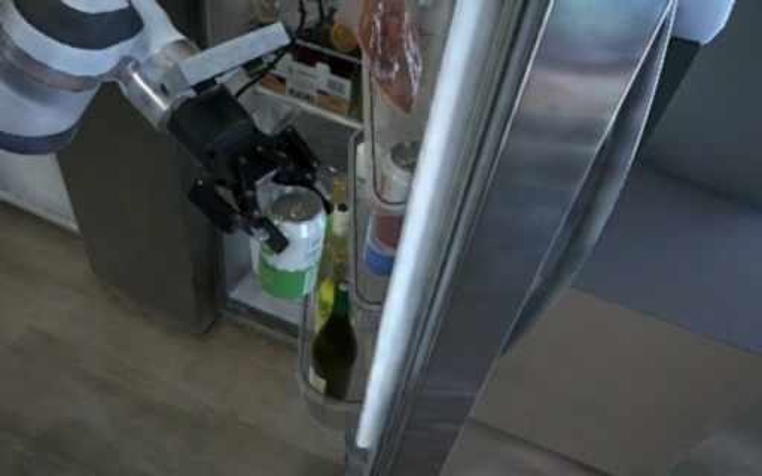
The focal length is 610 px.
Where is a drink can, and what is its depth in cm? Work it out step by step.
Pixel: (392, 174)
Edge pixels: (390, 202), (404, 141)
Size in pixels = sqrt((404 - 390)**2 + (202 - 141)**2) = 63 px
True size ~ 6.9 cm
Depth = focal length * true size / size in pixels = 610 * 6.9 / 63 = 66.8 cm
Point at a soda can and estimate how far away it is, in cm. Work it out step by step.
Pixel: (293, 271)
Edge pixels: (287, 298), (296, 186)
Size in pixels = sqrt((296 - 287)**2 + (298 - 186)**2) = 112 px
True size ~ 12.5 cm
Depth = focal length * true size / size in pixels = 610 * 12.5 / 112 = 68.1 cm
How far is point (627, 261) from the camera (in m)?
1.393
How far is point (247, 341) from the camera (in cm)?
185.9
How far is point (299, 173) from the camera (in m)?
0.634
